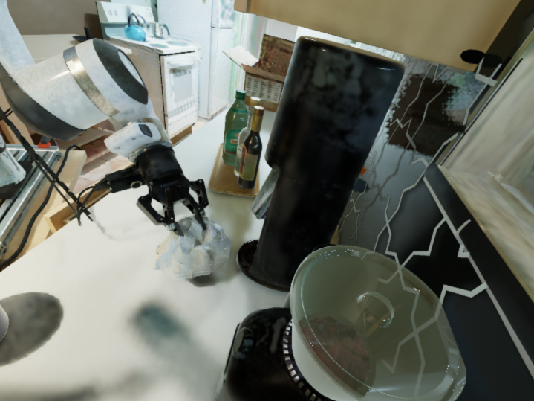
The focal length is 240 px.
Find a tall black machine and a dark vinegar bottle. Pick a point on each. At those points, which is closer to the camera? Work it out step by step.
Tall black machine: at (321, 117), depth: about 29.3 cm
Dark vinegar bottle: at (246, 180), depth: about 75.9 cm
Comparison: 29.3 < 75.9
Answer: tall black machine
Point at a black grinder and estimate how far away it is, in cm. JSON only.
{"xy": [410, 353], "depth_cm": 19.6}
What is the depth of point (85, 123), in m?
0.387
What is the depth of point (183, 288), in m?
0.489
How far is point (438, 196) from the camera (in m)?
0.294
